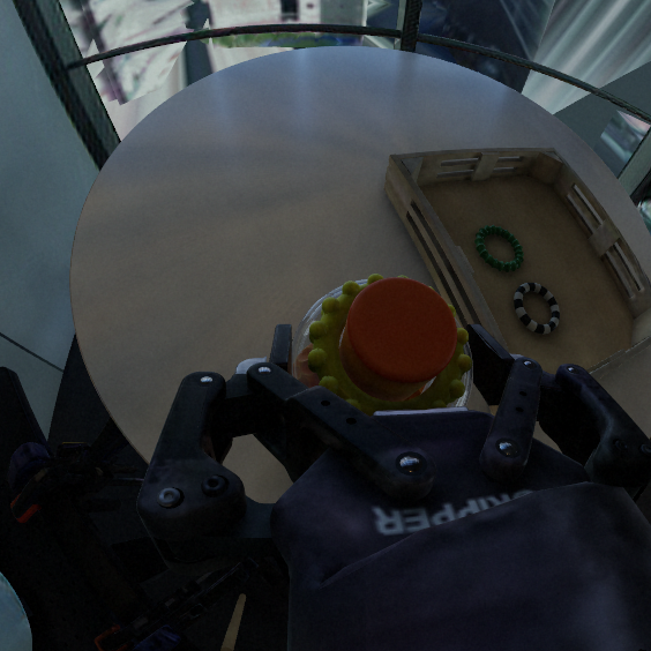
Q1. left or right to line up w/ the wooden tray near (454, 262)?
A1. right

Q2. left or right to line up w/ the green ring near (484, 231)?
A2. right

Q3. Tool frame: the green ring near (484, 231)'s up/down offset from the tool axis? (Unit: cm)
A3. 2.4 up

